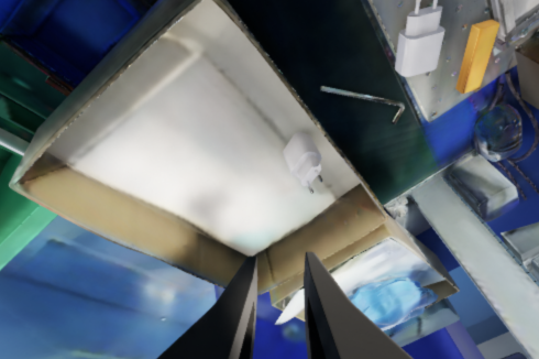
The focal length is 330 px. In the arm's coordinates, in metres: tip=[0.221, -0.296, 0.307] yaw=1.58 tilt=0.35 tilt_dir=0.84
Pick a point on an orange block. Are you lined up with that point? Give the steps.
Orange block: pixel (482, 47)
Going straight down, the gripper lands at: (205, 17)
Gap right in the picture ≈ 0.298 m
Gap up in the picture ≈ -0.052 m
Picture right, in the arm's axes = (cos(yaw), sin(yaw)) = (cos(1.58), sin(1.58)) = (-0.009, 1.000)
Picture up, in the arm's axes = (-sin(yaw), cos(yaw)) = (-1.000, -0.009)
Move = gap right × picture right + gap up × picture up = 0.298 × (-0.009, 1.000) + (-0.052) × (-1.000, -0.009) = (0.049, 0.298) m
New position = tip + move = (0.221, -0.296) + (0.049, 0.298) = (0.270, 0.002) m
Length of the move = √(0.049² + 0.298²) = 0.302 m
Lined up (within 0.02 m)? 0.302 ≥ 0.02, so no
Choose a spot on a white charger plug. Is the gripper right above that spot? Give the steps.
White charger plug: pixel (413, 46)
Going straight down, the gripper lands at: (205, 17)
Gap right in the picture ≈ 0.200 m
Gap up in the picture ≈ -0.036 m
Picture right, in the arm's axes = (cos(yaw), sin(yaw)) = (cos(1.58), sin(1.58)) = (-0.009, 1.000)
Picture up, in the arm's axes = (-sin(yaw), cos(yaw)) = (-1.000, -0.009)
Move = gap right × picture right + gap up × picture up = 0.200 × (-0.009, 1.000) + (-0.036) × (-1.000, -0.009) = (0.034, 0.200) m
New position = tip + move = (0.221, -0.296) + (0.034, 0.200) = (0.255, -0.096) m
Length of the move = √(0.034² + 0.200²) = 0.203 m
Lined up (within 0.02 m)? 0.203 ≥ 0.02, so no
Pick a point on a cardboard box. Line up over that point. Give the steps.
Cardboard box: pixel (87, 211)
Going straight down, the gripper lands at: (205, 17)
Gap right in the picture ≈ -0.150 m
Gap up in the picture ≈ -0.154 m
Picture right, in the arm's axes = (cos(yaw), sin(yaw)) = (cos(1.58), sin(1.58)) = (-0.009, 1.000)
Picture up, in the arm's axes = (-sin(yaw), cos(yaw)) = (-1.000, -0.009)
Move = gap right × picture right + gap up × picture up = -0.150 × (-0.009, 1.000) + (-0.154) × (-1.000, -0.009) = (0.155, -0.149) m
New position = tip + move = (0.221, -0.296) + (0.155, -0.149) = (0.376, -0.445) m
Length of the move = √(0.155² + (-0.149)²) = 0.215 m
Lined up to begin with (within 0.02 m)? 0.215 ≥ 0.02, so no
